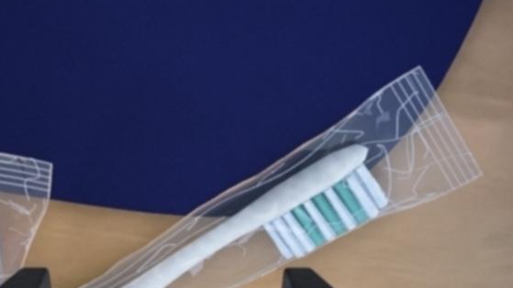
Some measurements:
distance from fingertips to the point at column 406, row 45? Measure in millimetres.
82

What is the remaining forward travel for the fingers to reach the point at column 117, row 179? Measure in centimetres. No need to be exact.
6

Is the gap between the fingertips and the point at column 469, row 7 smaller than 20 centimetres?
Yep

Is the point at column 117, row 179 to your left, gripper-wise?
Yep

